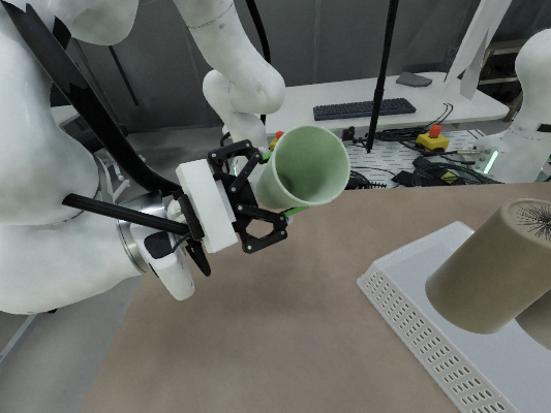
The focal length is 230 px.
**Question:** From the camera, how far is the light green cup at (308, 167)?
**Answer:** 33.4 cm

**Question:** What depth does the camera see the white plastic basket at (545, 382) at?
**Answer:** 27.7 cm

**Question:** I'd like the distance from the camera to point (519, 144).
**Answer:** 72.6 cm

